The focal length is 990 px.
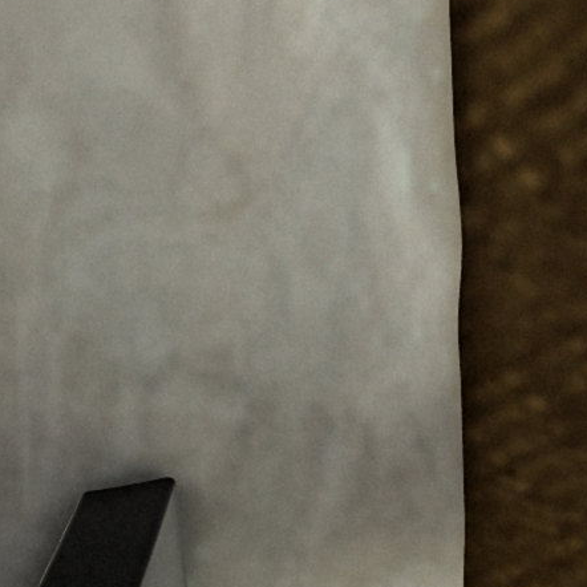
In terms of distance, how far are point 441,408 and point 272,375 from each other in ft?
0.056

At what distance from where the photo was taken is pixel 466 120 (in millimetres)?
91

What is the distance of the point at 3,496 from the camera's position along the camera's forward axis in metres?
0.079

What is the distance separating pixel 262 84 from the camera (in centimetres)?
7.4

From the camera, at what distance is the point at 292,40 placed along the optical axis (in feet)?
0.241

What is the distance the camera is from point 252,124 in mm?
74

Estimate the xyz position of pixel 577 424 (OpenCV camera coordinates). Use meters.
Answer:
(0.029, 0.013, 0.098)

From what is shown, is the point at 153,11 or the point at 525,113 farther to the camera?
the point at 525,113

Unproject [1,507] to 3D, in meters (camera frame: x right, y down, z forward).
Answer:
(-0.023, 0.017, 0.079)

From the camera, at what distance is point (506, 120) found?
0.296 ft

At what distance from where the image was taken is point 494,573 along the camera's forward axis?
0.105 meters

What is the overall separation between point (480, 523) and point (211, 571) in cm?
3.2

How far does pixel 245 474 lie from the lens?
8.4 cm

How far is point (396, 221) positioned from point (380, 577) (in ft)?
0.115

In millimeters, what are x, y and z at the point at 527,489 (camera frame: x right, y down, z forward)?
(24, 20, 101)

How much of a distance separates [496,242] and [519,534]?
0.033 m

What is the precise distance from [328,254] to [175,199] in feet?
0.042

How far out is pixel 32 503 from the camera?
80 millimetres
